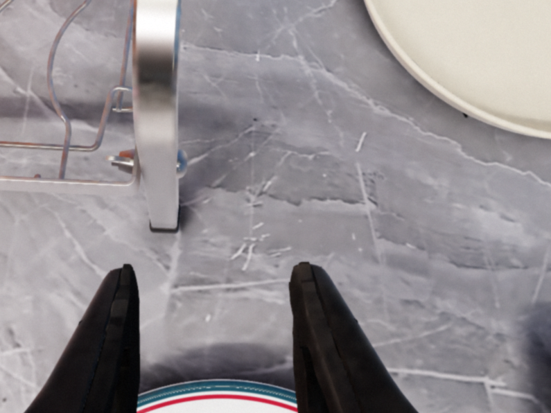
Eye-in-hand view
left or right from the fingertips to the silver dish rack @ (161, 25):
left
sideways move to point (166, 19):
12 millimetres left
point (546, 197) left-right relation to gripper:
right
